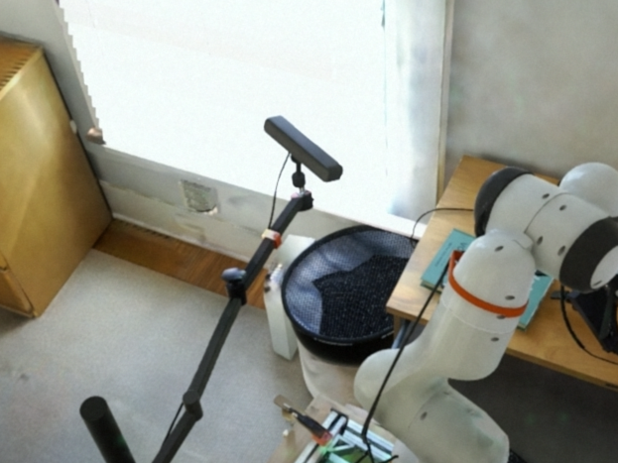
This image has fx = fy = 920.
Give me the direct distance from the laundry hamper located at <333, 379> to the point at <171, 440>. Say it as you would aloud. One hundred fourteen centimetres
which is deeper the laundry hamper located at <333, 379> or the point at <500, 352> The laundry hamper located at <333, 379>
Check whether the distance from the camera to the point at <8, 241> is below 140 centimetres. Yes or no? No
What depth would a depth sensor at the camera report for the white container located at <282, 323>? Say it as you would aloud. Two hundred fifty-nine centimetres
